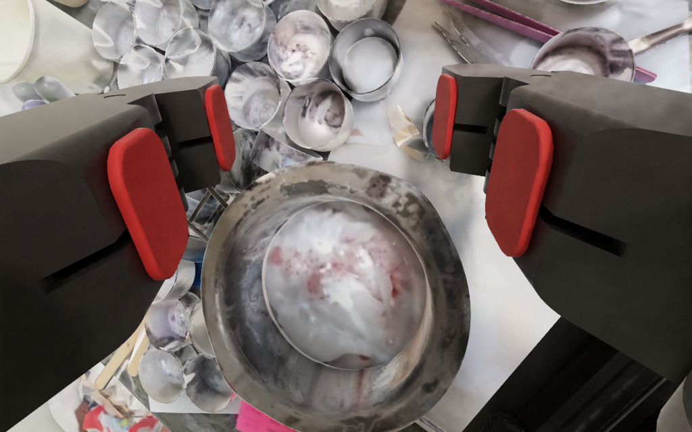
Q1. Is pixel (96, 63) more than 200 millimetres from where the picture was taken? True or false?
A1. True

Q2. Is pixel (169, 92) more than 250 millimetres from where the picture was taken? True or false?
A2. False

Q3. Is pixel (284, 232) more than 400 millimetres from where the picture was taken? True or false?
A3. False

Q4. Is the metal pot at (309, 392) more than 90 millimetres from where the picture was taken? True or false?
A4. True

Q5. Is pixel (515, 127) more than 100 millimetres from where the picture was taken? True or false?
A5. False

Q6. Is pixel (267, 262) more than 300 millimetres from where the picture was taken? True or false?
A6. False

